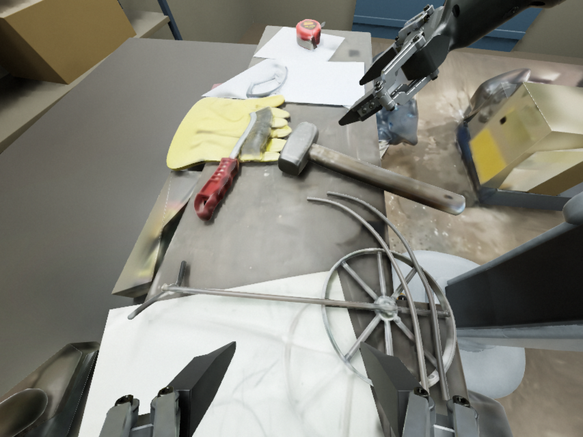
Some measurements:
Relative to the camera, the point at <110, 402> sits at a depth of 22.8 cm.
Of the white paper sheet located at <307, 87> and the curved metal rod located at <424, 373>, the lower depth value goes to the curved metal rod.
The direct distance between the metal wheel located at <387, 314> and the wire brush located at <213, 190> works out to 30.7 cm.
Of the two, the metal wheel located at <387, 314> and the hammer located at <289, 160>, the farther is the hammer.
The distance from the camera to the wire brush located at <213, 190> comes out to 33.8 cm.
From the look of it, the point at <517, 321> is 43.3 cm from the camera.
